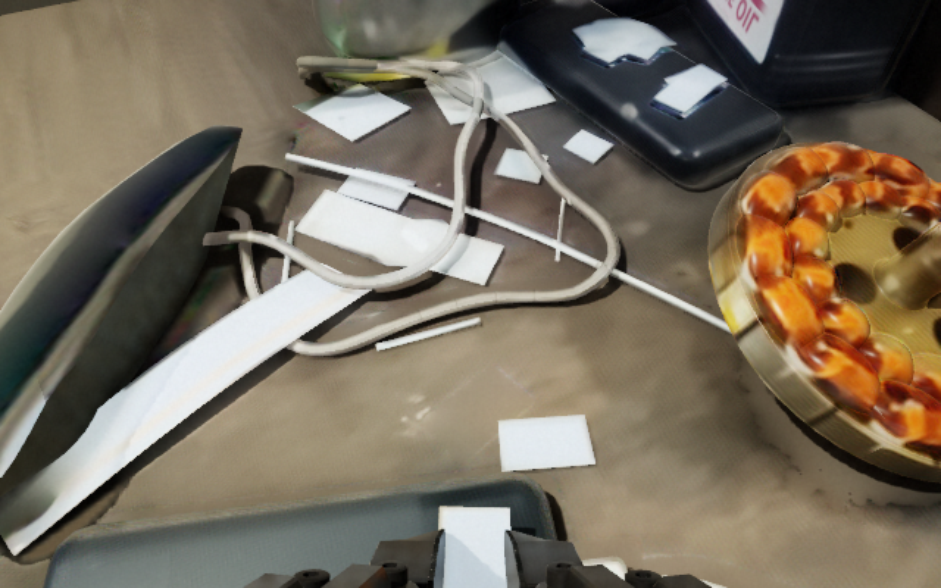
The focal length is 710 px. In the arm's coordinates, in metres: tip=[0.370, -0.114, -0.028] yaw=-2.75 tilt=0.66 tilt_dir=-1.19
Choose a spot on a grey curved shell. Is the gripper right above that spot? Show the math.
Grey curved shell: pixel (46, 355)
Spot straight below the gripper: (474, 560)
Error right in the image ≈ -0.124 m
Error up in the image ≈ 0.048 m
Image right, in the arm's axes = (cos(yaw), sin(yaw)) = (cos(-2.75), sin(-2.75)) = (-0.924, -0.382)
Image up, in the arm's axes = (-sin(yaw), cos(yaw)) = (0.382, -0.924)
Move = error right · image right + error up · image up = -0.124 · (-0.924, -0.382) + 0.048 · (0.382, -0.924) = (0.133, 0.003) m
Target = tip + move = (0.370, -0.114) + (0.133, 0.003) = (0.503, -0.111) m
Distance to move = √(0.133² + 0.003²) = 0.133 m
Lined up (within 0.02 m)? 0.133 ≥ 0.02, so no
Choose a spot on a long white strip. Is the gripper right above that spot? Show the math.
Long white strip: pixel (158, 413)
Spot straight below the gripper: (474, 560)
Error right in the image ≈ -0.104 m
Error up in the image ≈ 0.050 m
Image right, in the arm's axes = (cos(yaw), sin(yaw)) = (cos(-2.75), sin(-2.75)) = (-0.924, -0.382)
Image up, in the arm's axes = (-sin(yaw), cos(yaw)) = (0.382, -0.924)
Move = error right · image right + error up · image up = -0.104 · (-0.924, -0.382) + 0.050 · (0.382, -0.924) = (0.115, -0.006) m
Target = tip + move = (0.370, -0.114) + (0.115, -0.006) = (0.485, -0.120) m
Distance to move = √(0.115² + (-0.006)²) = 0.115 m
Lined up (within 0.02 m)? 0.115 ≥ 0.02, so no
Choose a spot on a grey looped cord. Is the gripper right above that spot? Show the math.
Grey looped cord: pixel (366, 338)
Spot straight below the gripper: (474, 560)
Error right in the image ≈ -0.039 m
Error up in the image ≈ 0.084 m
Image right, in the arm's axes = (cos(yaw), sin(yaw)) = (cos(-2.75), sin(-2.75)) = (-0.924, -0.382)
Image up, in the arm's axes = (-sin(yaw), cos(yaw)) = (0.382, -0.924)
Move = error right · image right + error up · image up = -0.039 · (-0.924, -0.382) + 0.084 · (0.382, -0.924) = (0.068, -0.063) m
Target = tip + move = (0.370, -0.114) + (0.068, -0.063) = (0.438, -0.177) m
Distance to move = √(0.068² + (-0.063)²) = 0.093 m
Lined up (within 0.02 m)? 0.093 ≥ 0.02, so no
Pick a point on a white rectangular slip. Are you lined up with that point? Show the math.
White rectangular slip: pixel (516, 434)
Spot straight below the gripper: (474, 560)
Error right in the image ≈ 0.015 m
Error up in the image ≈ 0.046 m
Image right, in the arm's axes = (cos(yaw), sin(yaw)) = (cos(-2.75), sin(-2.75)) = (-0.924, -0.382)
Image up, in the arm's axes = (-sin(yaw), cos(yaw)) = (0.382, -0.924)
Move = error right · image right + error up · image up = 0.015 · (-0.924, -0.382) + 0.046 · (0.382, -0.924) = (0.004, -0.048) m
Target = tip + move = (0.370, -0.114) + (0.004, -0.048) = (0.374, -0.162) m
Distance to move = √(0.004² + (-0.048)²) = 0.048 m
Lined up (within 0.02 m)? 0.048 ≥ 0.02, so no
